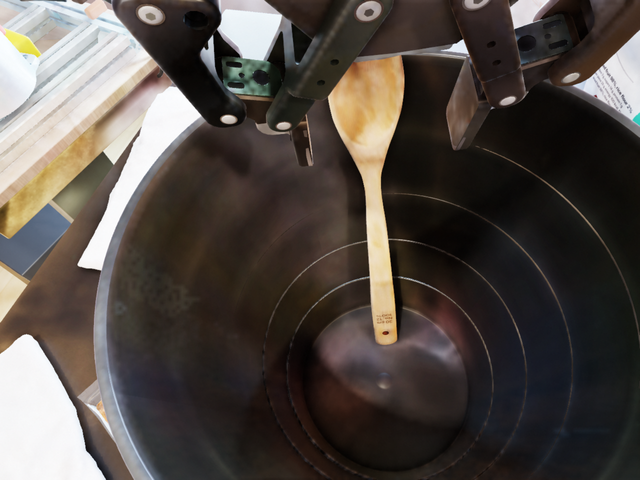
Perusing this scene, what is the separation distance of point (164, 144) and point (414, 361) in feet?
1.469

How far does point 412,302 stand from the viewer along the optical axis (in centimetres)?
44.4

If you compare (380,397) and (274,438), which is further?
(380,397)

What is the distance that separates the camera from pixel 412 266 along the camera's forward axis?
40.4cm

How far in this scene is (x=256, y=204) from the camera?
0.994 feet

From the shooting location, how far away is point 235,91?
13.9cm

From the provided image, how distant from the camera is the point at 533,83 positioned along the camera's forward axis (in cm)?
14.9

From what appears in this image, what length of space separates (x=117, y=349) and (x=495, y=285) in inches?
11.00

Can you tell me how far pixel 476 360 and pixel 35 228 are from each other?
1.373 metres

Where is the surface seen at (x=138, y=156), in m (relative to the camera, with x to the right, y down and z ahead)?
(-0.258, -0.119, 0.605)

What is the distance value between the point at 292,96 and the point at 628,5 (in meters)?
0.093

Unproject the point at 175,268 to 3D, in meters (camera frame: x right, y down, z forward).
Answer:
(-0.084, 0.017, 0.246)

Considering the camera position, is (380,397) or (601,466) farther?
(380,397)

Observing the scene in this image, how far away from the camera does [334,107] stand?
0.268 metres

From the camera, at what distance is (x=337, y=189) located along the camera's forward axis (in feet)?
1.100

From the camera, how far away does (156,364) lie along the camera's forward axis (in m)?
0.207

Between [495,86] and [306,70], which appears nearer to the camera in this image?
[306,70]
